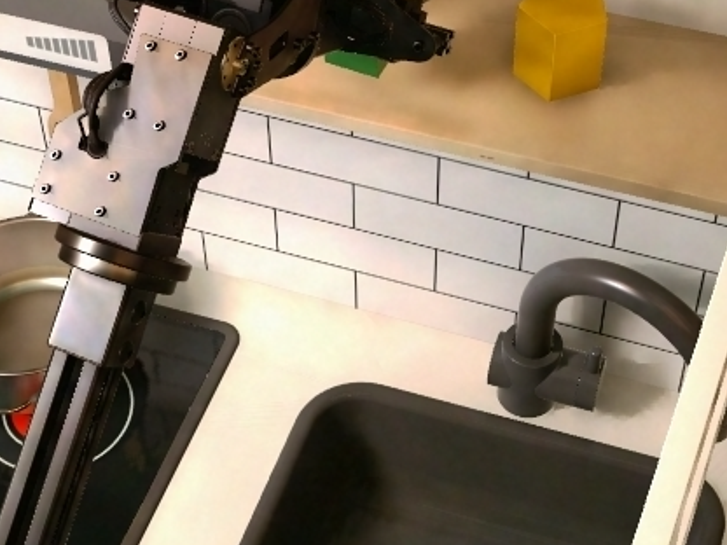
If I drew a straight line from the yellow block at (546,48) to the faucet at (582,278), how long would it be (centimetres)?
16.3 cm.
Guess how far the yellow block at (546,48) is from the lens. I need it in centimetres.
73.5 cm.
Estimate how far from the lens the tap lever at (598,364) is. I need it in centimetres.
92.7 cm.
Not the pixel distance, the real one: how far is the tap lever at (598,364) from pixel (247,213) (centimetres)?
22.3 cm.
